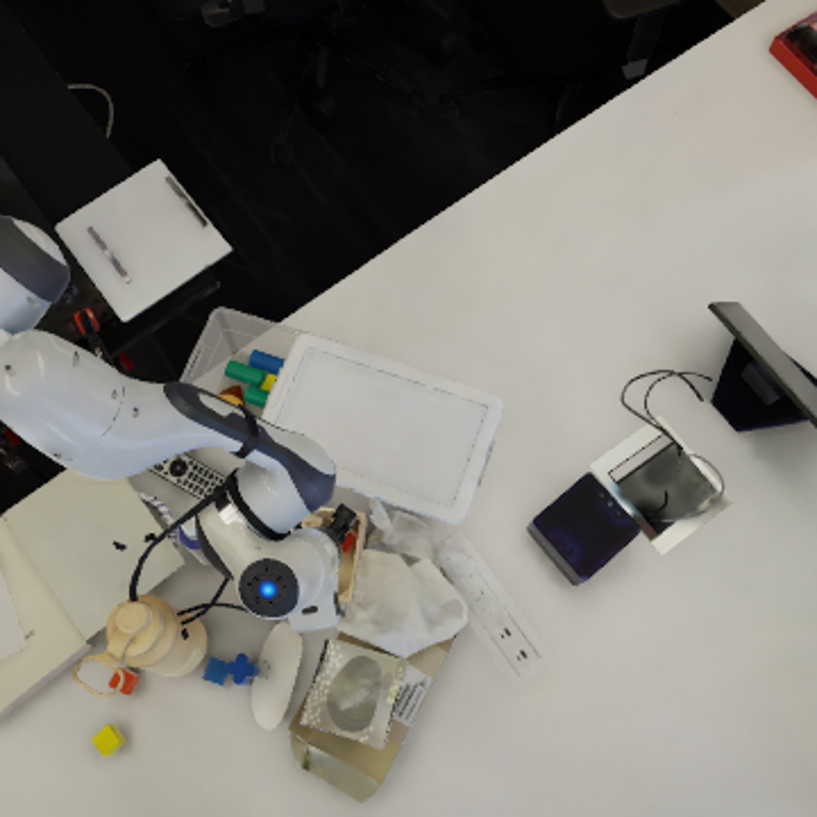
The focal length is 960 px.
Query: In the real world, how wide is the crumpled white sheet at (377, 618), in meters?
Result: about 0.17 m
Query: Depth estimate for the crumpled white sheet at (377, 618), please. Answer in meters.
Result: about 1.36 m
